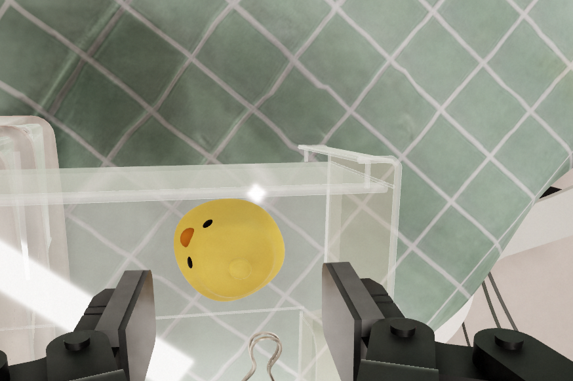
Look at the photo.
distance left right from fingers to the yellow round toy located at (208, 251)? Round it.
1 cm to the left
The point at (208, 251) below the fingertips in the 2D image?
no
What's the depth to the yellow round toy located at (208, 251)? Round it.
18 cm
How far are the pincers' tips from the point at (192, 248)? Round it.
4 cm
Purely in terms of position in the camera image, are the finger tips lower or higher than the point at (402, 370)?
higher
